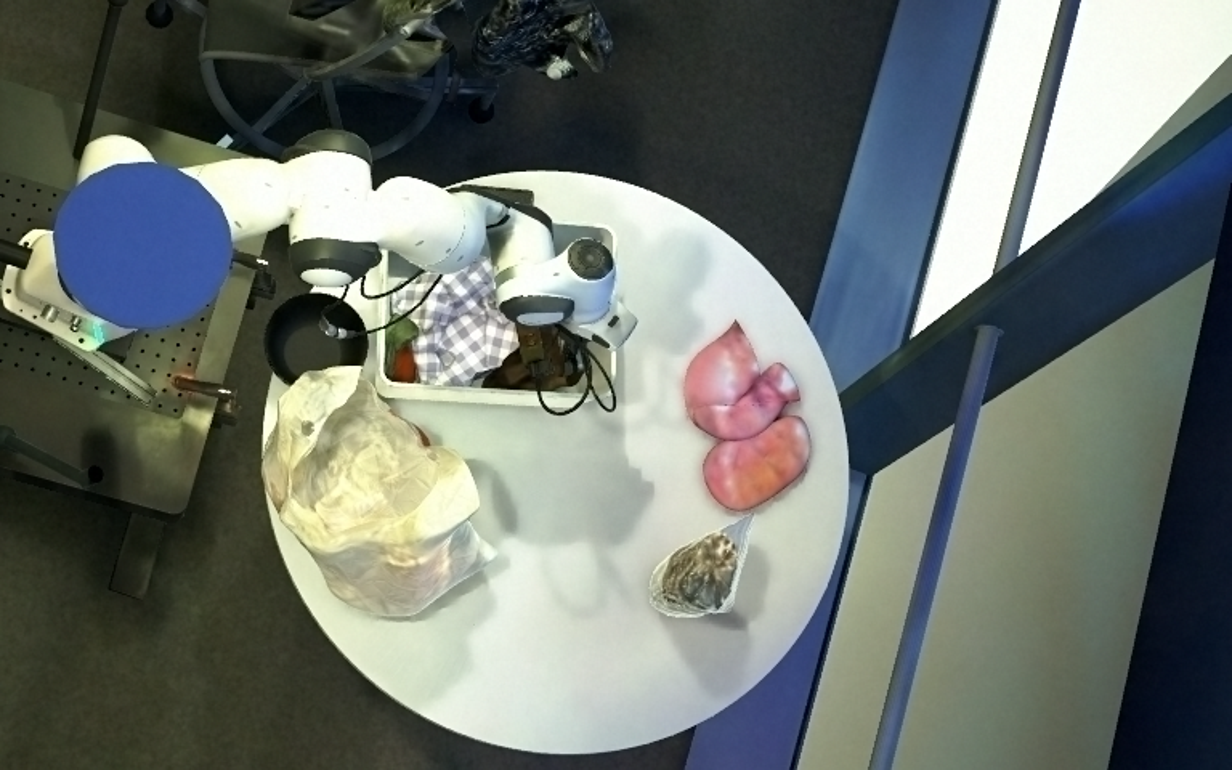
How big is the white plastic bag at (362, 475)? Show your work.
Physical size ≈ 40.5 cm
Edge pixels: (296, 382), (444, 592)
Apparent size = √((444 - 296)² + (592 - 382)²) = 257 px
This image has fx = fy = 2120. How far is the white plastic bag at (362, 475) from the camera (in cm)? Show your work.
Distance from the camera = focal length · physical size / apparent size = 2120 · 40.5 / 257 = 334.1 cm
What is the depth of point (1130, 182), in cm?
306.3
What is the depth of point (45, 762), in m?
3.902
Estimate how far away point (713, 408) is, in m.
3.567
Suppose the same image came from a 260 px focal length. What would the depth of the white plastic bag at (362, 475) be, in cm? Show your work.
Distance from the camera = focal length · physical size / apparent size = 260 · 40.5 / 257 = 41.0 cm
